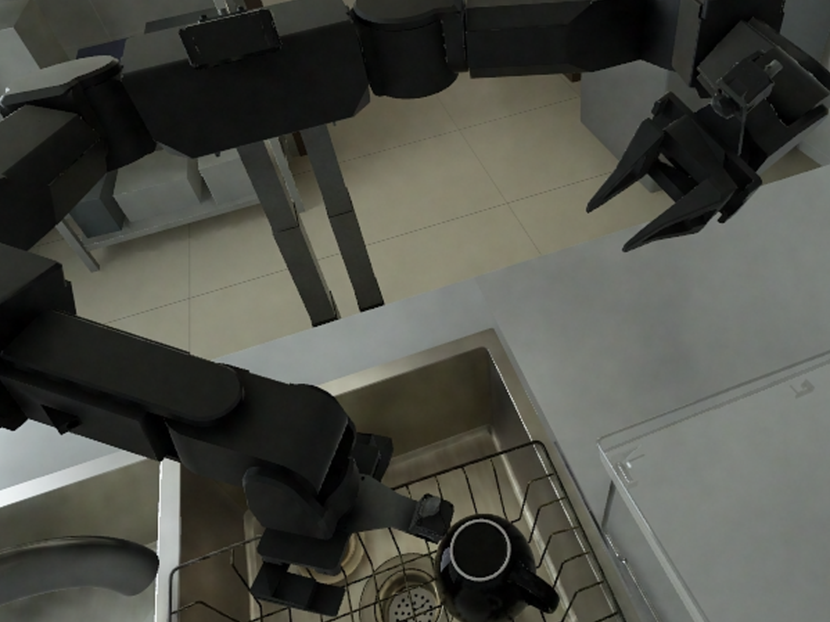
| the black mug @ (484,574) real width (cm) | 10.2 |
